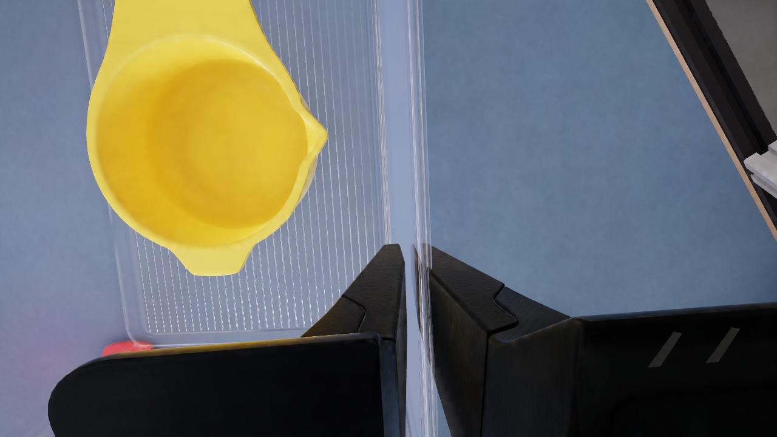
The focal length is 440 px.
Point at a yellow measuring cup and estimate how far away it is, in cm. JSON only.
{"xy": [188, 172], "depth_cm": 17.9}
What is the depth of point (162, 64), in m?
0.149
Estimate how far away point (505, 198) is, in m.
0.229
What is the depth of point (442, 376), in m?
0.086
